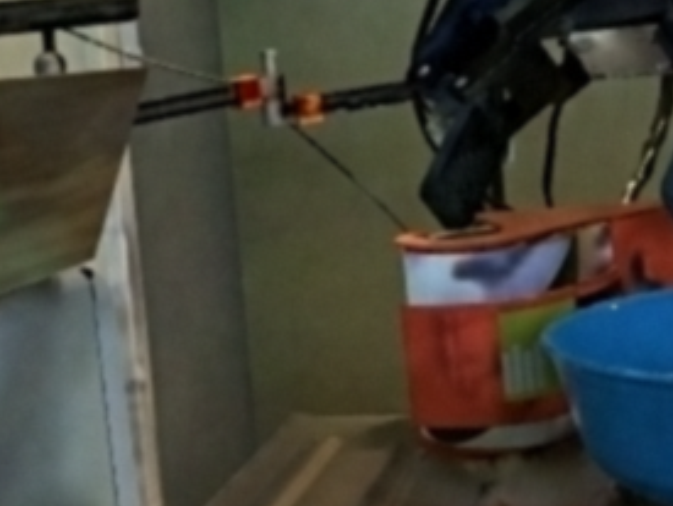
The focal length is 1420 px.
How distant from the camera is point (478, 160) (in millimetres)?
468

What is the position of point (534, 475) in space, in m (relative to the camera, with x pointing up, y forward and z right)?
(-0.059, 0.384, 0.052)

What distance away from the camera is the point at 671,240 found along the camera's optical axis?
0.43 m

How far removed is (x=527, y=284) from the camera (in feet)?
1.30

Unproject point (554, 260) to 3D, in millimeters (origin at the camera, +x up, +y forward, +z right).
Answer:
(-2, 399, 59)

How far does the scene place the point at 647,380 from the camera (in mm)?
313

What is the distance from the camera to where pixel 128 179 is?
6.875 ft

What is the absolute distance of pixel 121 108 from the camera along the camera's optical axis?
46.3 cm

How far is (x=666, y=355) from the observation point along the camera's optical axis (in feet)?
1.32

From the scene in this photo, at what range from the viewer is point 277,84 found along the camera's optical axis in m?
1.42

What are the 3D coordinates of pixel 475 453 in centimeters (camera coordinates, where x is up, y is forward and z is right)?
(-5.6, 40.4, 3.8)

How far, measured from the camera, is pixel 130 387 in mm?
2099
